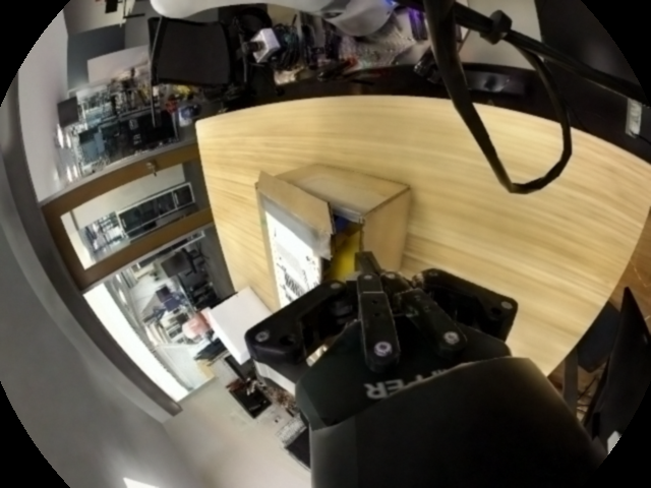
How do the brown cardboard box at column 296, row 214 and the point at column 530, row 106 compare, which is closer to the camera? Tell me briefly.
The brown cardboard box at column 296, row 214 is the nearer one.
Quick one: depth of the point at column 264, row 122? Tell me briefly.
Roughly 382 millimeters.
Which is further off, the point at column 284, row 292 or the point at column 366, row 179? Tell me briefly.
The point at column 284, row 292 is the more distant one.
